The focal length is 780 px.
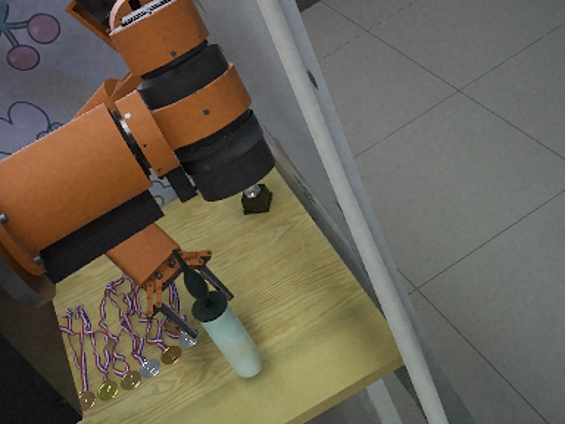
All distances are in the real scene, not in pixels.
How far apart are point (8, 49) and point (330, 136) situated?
2.818ft

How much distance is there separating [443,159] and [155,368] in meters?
1.457

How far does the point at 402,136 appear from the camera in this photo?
8.623 ft

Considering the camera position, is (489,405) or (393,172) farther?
(393,172)

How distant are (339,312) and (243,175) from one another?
638 mm

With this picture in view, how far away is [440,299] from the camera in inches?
83.58

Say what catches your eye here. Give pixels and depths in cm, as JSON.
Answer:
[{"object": "pump bottle", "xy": [234, 336], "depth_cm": 115.4}, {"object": "striped medal ribbon", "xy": [149, 327], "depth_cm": 136.8}]

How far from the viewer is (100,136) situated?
624mm

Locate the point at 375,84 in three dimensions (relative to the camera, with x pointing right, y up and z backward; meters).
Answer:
(0.343, 0.468, -2.871)

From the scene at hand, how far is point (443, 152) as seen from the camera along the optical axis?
2.510 m

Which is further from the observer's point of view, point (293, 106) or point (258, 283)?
point (258, 283)

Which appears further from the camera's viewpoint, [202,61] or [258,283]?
[258,283]

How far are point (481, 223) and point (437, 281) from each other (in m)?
0.235

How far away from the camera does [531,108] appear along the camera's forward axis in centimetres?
251.5

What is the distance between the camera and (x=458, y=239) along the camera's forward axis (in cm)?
224.6

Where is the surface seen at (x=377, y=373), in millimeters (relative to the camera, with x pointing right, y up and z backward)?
(141, -240, -1165)

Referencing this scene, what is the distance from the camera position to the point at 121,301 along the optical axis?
4.725 feet

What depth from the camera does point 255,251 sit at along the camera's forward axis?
141.4 cm
